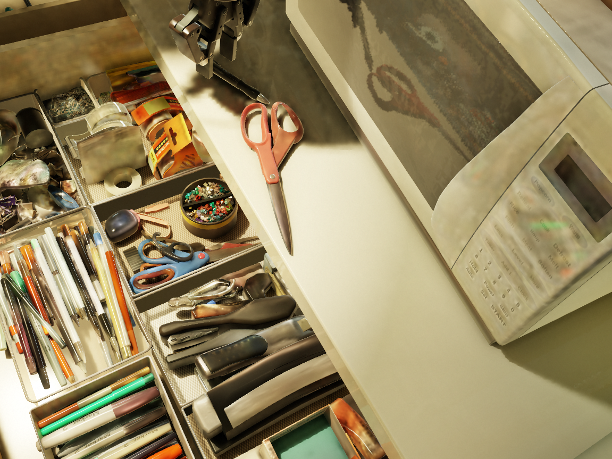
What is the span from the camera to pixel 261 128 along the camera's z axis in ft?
2.43

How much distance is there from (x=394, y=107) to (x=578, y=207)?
24.7cm

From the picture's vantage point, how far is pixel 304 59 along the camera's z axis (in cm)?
82.7

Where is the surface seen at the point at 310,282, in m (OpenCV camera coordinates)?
(0.005, 0.057, 0.655)

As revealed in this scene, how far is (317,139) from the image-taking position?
75.9cm

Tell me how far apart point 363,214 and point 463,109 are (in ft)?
0.66

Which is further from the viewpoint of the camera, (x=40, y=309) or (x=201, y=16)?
(x=40, y=309)

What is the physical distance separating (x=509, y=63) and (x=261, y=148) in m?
0.32

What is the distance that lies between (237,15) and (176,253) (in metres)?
0.33

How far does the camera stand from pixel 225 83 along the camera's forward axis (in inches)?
30.89

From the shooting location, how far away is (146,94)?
0.95m

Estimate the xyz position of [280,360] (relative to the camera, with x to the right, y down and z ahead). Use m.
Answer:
(-0.031, 0.158, 0.734)

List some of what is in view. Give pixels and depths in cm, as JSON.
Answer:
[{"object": "clear tape dispenser", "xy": [122, 150], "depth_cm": 89.0}, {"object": "black pen", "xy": [256, 95], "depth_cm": 76.4}]

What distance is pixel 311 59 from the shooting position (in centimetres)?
81.5

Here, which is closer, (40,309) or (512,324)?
(512,324)

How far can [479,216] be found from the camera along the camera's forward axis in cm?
56.4

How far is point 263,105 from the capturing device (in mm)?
753

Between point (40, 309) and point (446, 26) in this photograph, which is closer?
point (446, 26)
